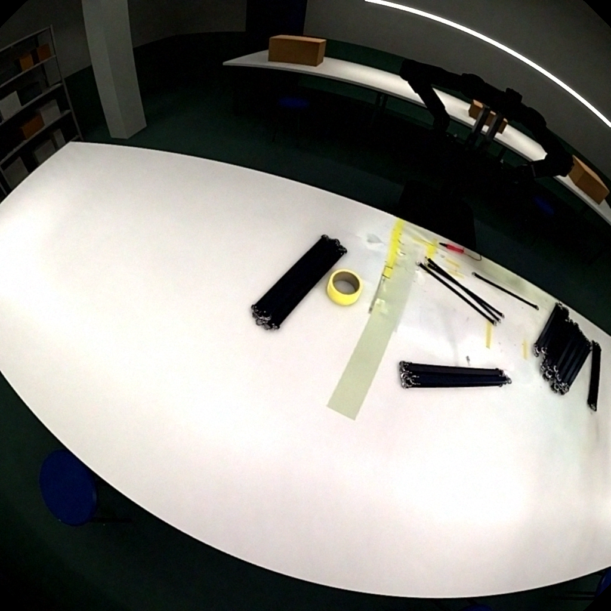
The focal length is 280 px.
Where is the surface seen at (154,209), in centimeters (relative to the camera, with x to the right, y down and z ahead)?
(-57.5, -36.5, 93.9)

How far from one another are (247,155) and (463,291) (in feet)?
7.67

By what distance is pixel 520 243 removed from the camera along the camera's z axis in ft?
7.57

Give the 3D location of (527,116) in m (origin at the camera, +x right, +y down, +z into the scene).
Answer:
(1.213, -1.037, 0.970)

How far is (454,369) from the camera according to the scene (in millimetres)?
729

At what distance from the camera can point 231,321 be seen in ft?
2.46

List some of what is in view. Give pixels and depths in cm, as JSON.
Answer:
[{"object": "black strap", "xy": [479, 372], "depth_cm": 73.1}]

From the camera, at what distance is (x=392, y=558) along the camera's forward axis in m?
0.47

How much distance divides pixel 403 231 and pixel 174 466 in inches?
41.36

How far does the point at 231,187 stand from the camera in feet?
3.39

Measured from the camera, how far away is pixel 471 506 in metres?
0.54

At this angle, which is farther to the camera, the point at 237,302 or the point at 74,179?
the point at 74,179

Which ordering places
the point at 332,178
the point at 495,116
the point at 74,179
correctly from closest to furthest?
the point at 74,179
the point at 495,116
the point at 332,178

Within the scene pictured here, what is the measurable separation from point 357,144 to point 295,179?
108.7 cm

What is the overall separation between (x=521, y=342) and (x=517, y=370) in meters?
0.12

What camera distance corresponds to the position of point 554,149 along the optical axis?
89.0cm

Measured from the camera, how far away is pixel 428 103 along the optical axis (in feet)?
3.57

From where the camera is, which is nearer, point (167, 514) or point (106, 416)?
point (167, 514)
